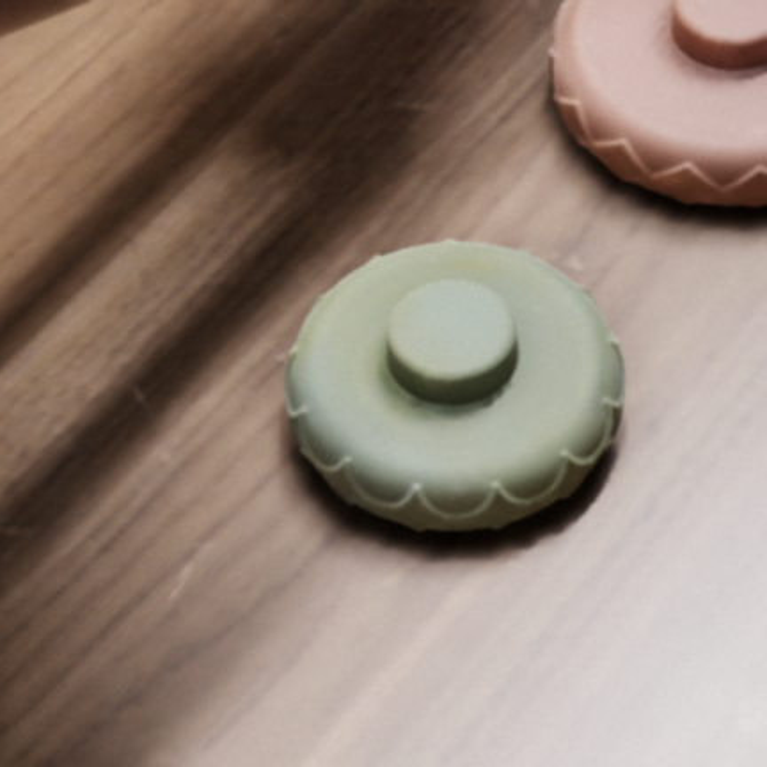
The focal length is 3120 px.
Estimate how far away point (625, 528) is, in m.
0.596
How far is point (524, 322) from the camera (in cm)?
60.7
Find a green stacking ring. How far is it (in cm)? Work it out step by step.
Location: (535, 391)
Opposite edges: (284, 385), (624, 385)
Apparent size = 624 - 284 = 340 px
Real size: about 6.5 cm
Distance = focal length * real size / apparent size = 3120 * 6.5 / 340 = 59.6 cm
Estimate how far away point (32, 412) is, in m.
0.630
